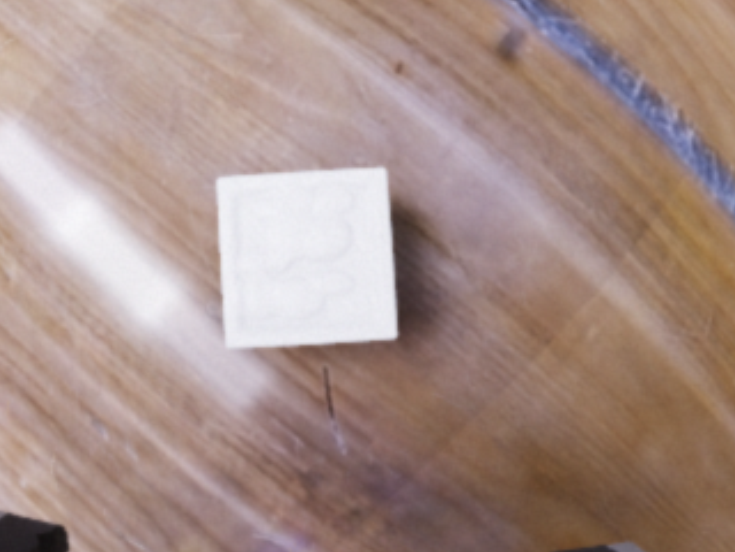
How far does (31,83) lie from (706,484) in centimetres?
38.1

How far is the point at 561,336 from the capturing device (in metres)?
0.244

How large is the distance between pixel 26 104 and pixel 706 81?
0.332 metres

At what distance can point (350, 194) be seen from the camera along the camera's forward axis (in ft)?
0.587

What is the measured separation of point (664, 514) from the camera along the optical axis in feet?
0.819

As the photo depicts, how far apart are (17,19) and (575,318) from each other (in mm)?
292

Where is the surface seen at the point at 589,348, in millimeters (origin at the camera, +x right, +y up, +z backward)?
(99, -32, -245)

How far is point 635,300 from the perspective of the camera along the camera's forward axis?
248 mm

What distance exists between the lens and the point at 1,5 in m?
0.218

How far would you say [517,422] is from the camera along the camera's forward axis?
24.1cm

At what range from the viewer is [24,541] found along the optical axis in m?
0.067

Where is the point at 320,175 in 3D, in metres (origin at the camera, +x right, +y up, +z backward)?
(-0.014, 0.031, -0.177)

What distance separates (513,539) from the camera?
0.791ft
